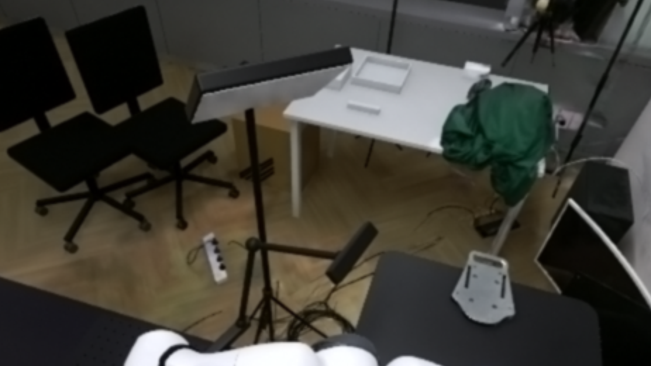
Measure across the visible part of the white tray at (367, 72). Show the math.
Real size: about 27.9 cm
Edges: (356, 69), (407, 79)
Size in the image = sqrt((407 - 356)^2 + (79 - 69)^2) = 52 px
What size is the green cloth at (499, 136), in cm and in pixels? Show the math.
Real size: about 45.6 cm
Edges: (475, 170), (536, 88)
Size in the image = sqrt((536 - 475)^2 + (170 - 88)^2) = 102 px
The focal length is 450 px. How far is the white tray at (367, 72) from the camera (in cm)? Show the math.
Depth = focal length * real size / size in the image = 450 * 27.9 / 52 = 241.4 cm
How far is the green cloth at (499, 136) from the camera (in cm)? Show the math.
Depth = focal length * real size / size in the image = 450 * 45.6 / 102 = 201.2 cm
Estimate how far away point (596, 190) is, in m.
2.213
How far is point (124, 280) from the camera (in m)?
2.344
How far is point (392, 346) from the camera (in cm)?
128.9
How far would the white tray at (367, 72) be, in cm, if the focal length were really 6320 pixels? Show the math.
Depth = focal length * real size / size in the image = 6320 * 27.9 / 52 = 3390.9 cm
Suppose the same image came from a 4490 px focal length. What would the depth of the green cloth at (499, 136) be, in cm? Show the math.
Depth = focal length * real size / size in the image = 4490 * 45.6 / 102 = 2007.3 cm
